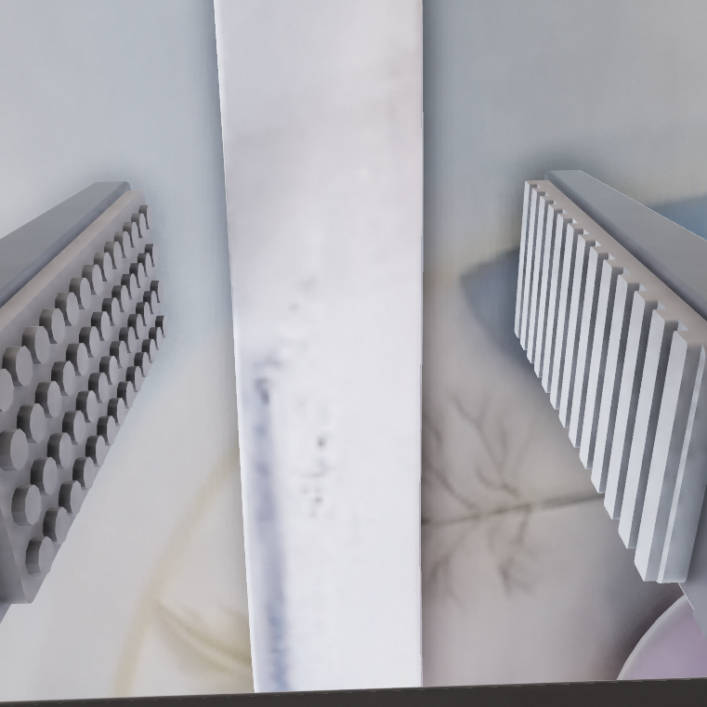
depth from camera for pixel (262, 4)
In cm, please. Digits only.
9.7

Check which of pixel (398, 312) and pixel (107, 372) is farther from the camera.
pixel (398, 312)

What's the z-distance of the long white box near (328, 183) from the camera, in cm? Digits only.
10.2

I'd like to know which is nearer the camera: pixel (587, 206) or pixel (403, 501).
pixel (587, 206)

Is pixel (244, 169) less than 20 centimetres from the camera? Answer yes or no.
Yes

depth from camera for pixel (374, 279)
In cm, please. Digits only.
10.5

